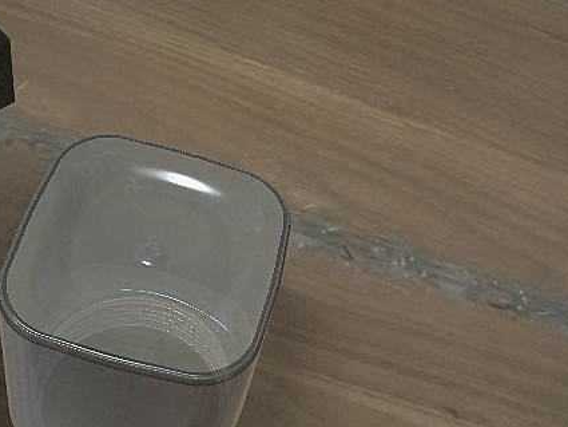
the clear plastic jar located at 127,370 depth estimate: 287 mm
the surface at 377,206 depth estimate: 499 mm
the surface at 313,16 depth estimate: 571 mm
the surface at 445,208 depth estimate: 507 mm
